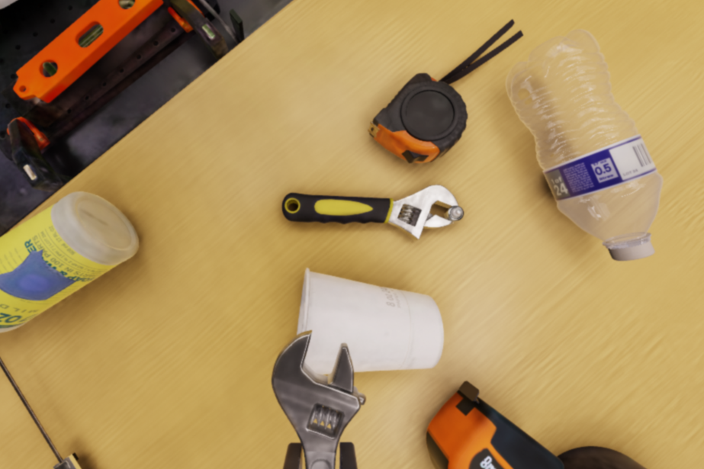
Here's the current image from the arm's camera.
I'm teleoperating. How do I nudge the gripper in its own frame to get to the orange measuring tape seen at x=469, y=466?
11.2 cm right; 5.6 cm down; 8.7 cm forward
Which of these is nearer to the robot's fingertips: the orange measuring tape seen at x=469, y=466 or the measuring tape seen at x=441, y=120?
the orange measuring tape
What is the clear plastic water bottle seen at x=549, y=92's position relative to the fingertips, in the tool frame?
19.0 cm right; 24.0 cm up; 7.0 cm forward
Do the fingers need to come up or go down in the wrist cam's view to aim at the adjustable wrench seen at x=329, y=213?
up
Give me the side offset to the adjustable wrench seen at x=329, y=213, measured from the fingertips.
0.6 cm right
